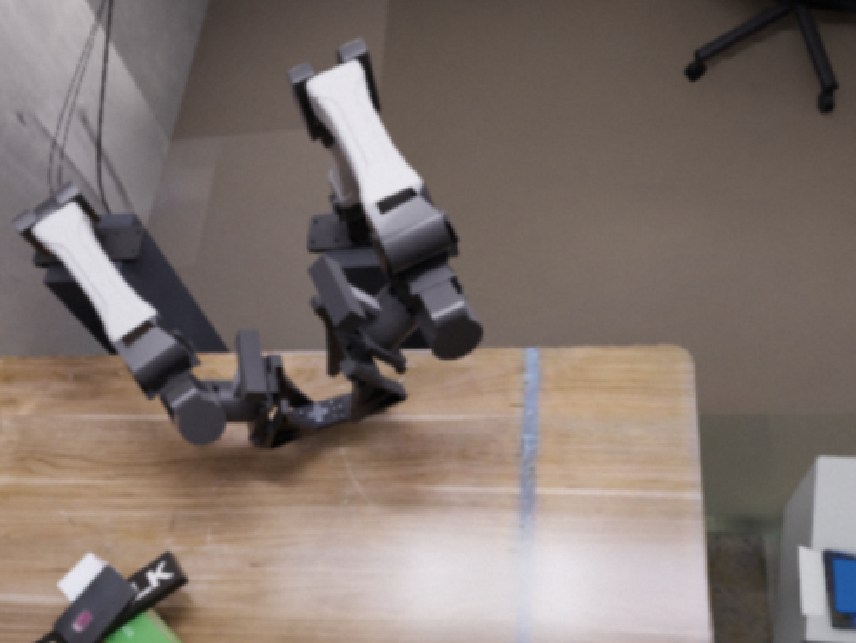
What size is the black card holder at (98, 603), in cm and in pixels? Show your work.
Real size ≈ 10.0 cm
Opposite edges: (67, 641), (124, 578)
Size in the image = √((124 − 67)² + (641 − 578)²) = 85 px
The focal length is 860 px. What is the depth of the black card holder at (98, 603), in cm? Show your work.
Distance = focal length × real size ÷ size in the image = 860 × 10.0 ÷ 85 = 101.2 cm
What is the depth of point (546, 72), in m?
2.650
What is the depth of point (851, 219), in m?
2.215
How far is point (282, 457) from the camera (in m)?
1.241
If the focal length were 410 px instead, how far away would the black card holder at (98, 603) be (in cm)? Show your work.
Distance = focal length × real size ÷ size in the image = 410 × 10.0 ÷ 85 = 48.2 cm
